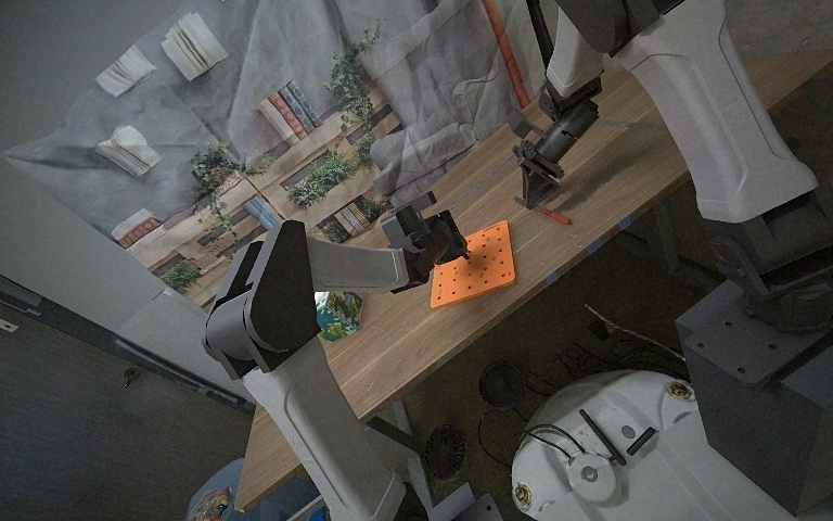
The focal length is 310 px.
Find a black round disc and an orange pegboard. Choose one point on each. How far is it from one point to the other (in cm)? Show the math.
Black round disc: at (441, 455), depth ≈ 129.7 cm
Orange pegboard: at (495, 250), depth ≈ 70.6 cm
Offset in the image plane ≈ 85.1 cm
Depth offset = 129.7 - 70.6 = 59.1 cm
Distance = √(offset in the image plane² + depth offset²) = √(85.1² + 59.1²) = 103.6 cm
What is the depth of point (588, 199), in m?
0.65
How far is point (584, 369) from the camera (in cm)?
123.0
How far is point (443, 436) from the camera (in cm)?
137.3
